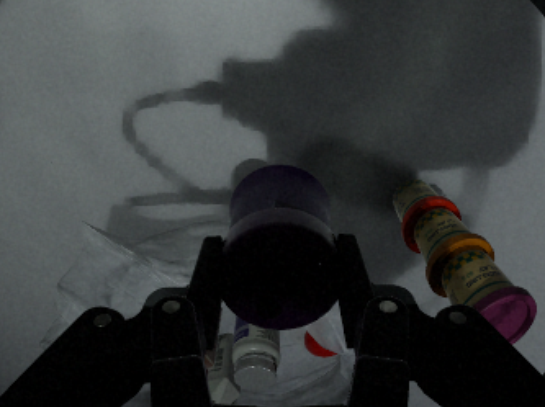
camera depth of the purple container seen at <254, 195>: 14.9 cm
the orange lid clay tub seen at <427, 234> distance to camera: 25.8 cm
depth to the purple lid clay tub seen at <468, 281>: 20.3 cm
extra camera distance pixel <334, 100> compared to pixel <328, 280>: 17.2 cm
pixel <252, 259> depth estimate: 11.9 cm
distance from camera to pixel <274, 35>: 27.0 cm
